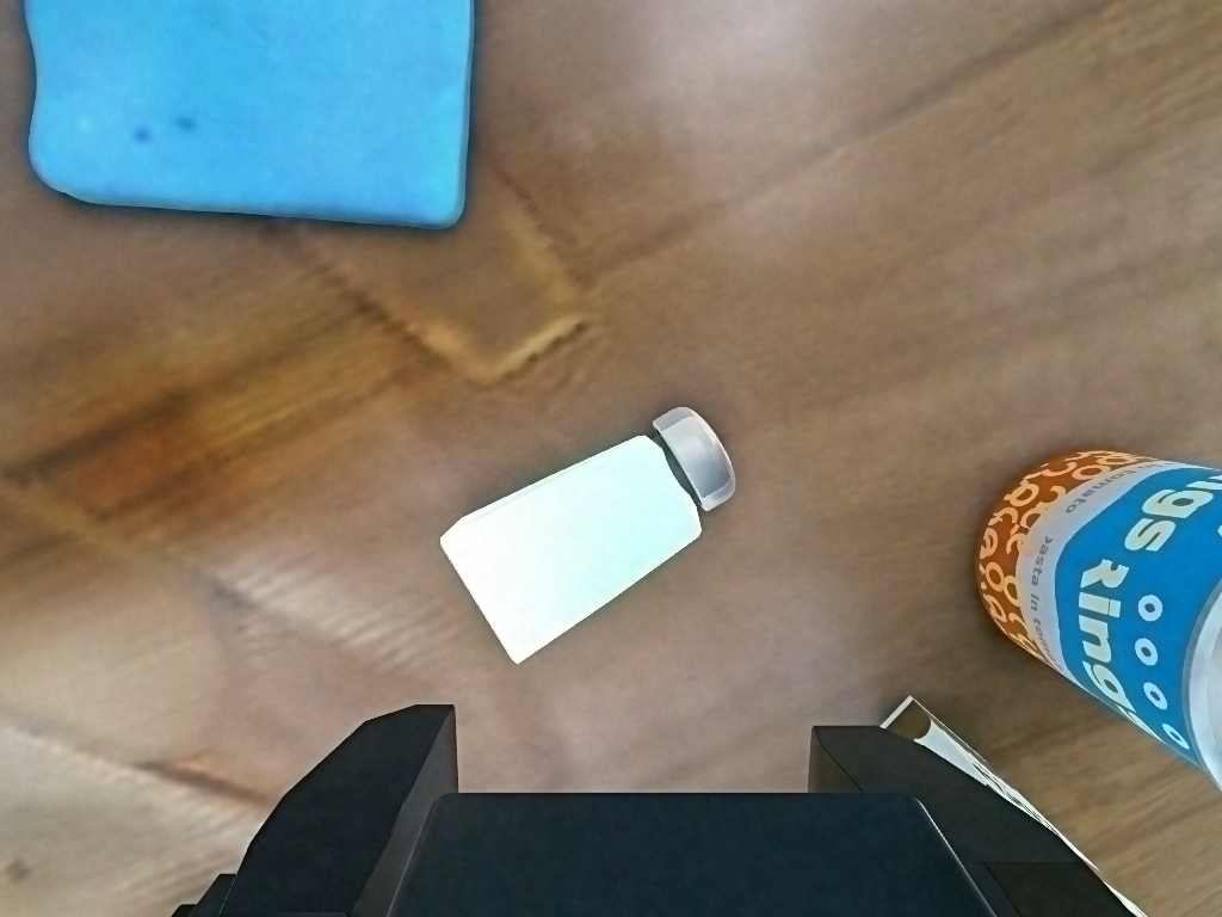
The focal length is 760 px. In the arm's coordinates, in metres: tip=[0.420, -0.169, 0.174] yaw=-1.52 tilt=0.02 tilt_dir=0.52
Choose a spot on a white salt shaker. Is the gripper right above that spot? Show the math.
White salt shaker: at (518, 572)
Spot straight below the gripper: (624, 568)
Offset right in the image ≈ -0.027 m
Offset up in the image ≈ 0.008 m
Image right, in the arm's axes = (cos(yaw), sin(yaw)) = (cos(-1.52), sin(-1.52)) = (0.051, -0.999)
Image up, in the arm's axes = (-sin(yaw), cos(yaw)) = (0.999, 0.051)
Move = offset right × image right + offset up × image up = -0.027 × (0.051, -0.999) + 0.008 × (0.999, 0.051) = (0.007, 0.027) m
Target = tip + move = (0.420, -0.169) + (0.007, 0.027) = (0.427, -0.142) m
Length of the move = √(0.007² + 0.027²) = 0.028 m
Lined up (within 0.02 m)? 0.028 ≥ 0.02, so no
